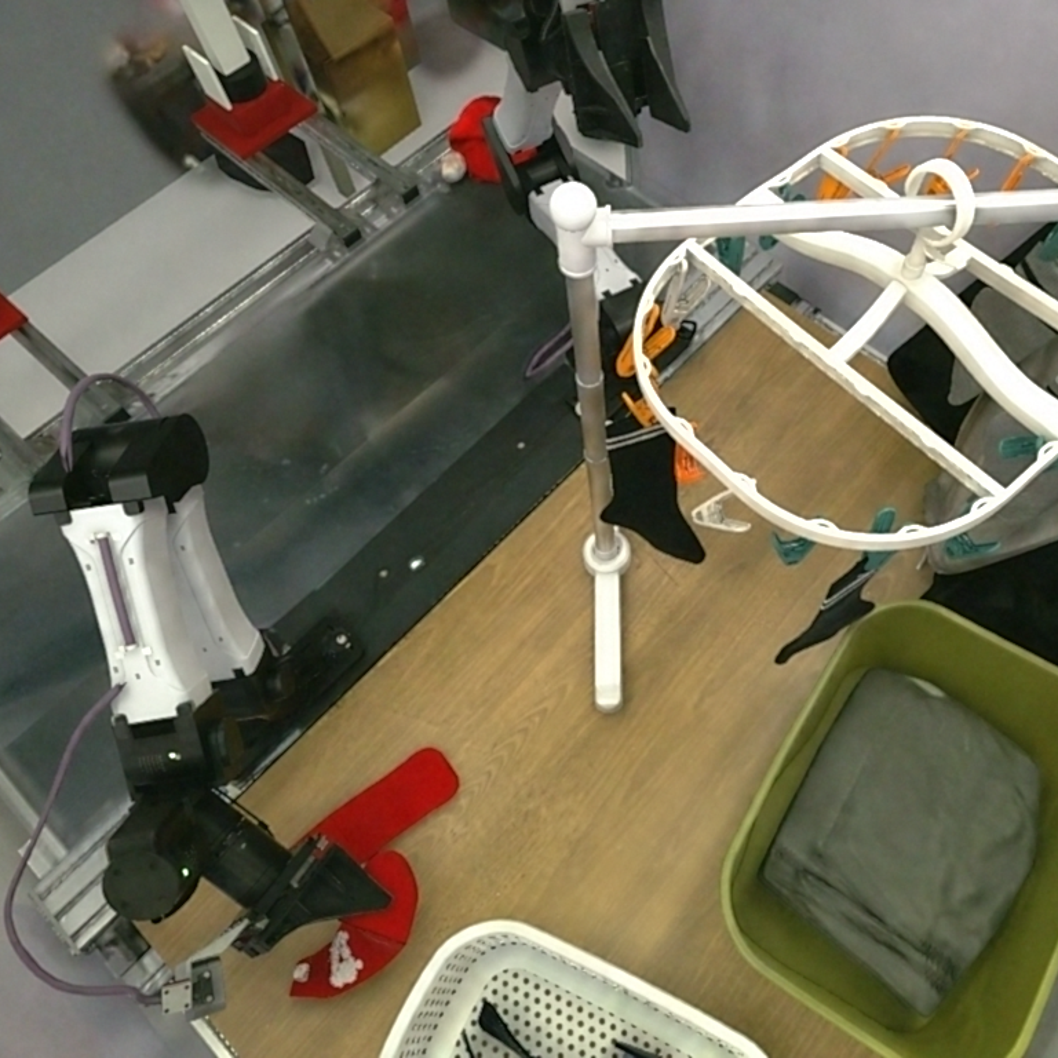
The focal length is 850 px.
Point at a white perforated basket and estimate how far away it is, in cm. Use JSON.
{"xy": [697, 1047], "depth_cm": 83.0}
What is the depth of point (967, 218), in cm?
55.0
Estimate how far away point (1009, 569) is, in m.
0.93
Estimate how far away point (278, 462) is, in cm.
112.2
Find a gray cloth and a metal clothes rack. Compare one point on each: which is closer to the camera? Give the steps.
Gray cloth: at (947, 818), depth ~ 84.1 cm
Metal clothes rack: at (617, 226), depth ~ 55.5 cm
Depths: 55.5 < 84.1
Closer: metal clothes rack
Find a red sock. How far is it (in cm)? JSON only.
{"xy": [371, 941], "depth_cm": 82.3}
